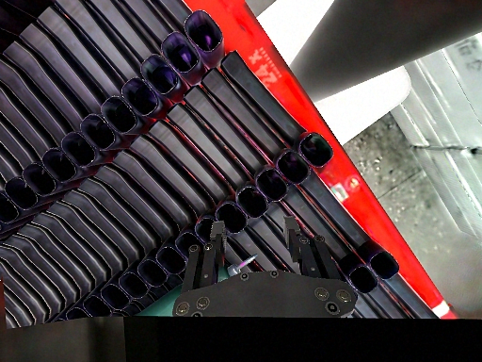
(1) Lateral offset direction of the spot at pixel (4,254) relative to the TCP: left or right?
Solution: left
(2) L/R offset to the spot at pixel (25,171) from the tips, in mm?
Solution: left: 216 millimeters
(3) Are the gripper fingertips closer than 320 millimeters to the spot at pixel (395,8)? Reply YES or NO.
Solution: YES
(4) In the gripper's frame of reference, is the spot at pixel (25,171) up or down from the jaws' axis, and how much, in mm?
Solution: up: 22 millimeters
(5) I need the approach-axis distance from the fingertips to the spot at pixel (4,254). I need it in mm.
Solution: 58 millimeters
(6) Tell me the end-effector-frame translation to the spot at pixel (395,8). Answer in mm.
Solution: right: 124 millimeters / up: 154 millimeters / forward: 97 millimeters
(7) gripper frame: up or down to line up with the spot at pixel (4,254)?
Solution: down
